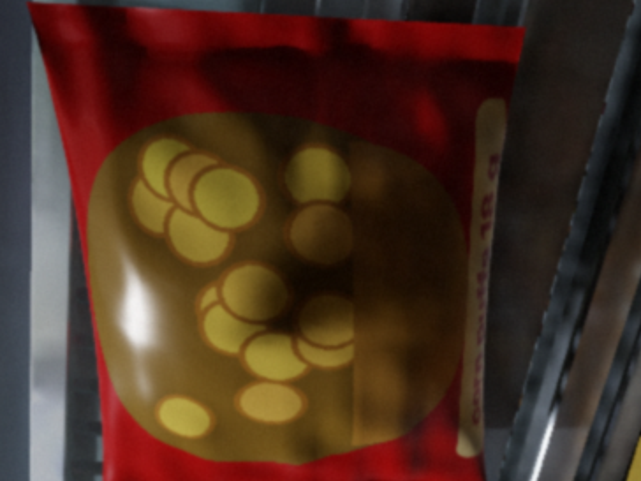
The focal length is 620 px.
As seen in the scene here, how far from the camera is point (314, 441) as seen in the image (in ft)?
0.371

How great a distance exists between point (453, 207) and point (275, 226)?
3.0cm

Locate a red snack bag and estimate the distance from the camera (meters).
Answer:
[342, 302], 0.100 meters

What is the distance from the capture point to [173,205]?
9.9 centimetres

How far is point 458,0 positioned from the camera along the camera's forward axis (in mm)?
117

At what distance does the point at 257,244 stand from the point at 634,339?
124mm

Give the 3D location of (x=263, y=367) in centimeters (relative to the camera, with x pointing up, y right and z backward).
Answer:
(-2.1, -0.9, -10.3)

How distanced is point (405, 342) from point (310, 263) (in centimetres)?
2.2

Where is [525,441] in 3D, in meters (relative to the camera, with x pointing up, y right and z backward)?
(-0.052, 0.053, -0.161)

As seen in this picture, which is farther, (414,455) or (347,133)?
(414,455)

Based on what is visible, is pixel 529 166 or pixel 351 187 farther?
pixel 529 166

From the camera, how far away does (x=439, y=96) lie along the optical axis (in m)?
0.104

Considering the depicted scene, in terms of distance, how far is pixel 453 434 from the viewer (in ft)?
0.403

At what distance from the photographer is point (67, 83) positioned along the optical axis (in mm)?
103

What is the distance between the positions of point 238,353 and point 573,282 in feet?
0.283

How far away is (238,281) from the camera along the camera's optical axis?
98mm

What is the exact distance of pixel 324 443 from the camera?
11.4cm
